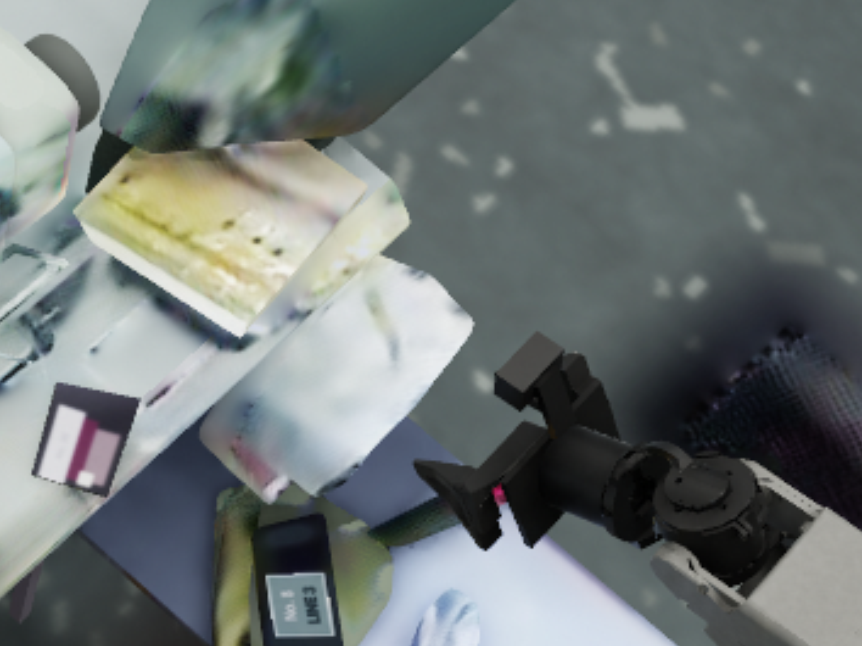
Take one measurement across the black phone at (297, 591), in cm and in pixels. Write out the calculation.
Physical span: about 8.0 cm
Edges: (258, 597), (336, 586)
Apparent span = sqrt((336 - 258)^2 + (597 - 586)^2) = 79 px
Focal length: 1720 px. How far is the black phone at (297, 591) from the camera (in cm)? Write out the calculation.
Depth = focal length * physical span / apparent span = 1720 * 8.0 / 79 = 174.2 cm
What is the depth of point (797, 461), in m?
2.507
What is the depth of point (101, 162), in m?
1.452
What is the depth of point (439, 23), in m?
1.564
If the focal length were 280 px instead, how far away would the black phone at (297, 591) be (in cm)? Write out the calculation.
Depth = focal length * physical span / apparent span = 280 * 8.0 / 79 = 28.4 cm
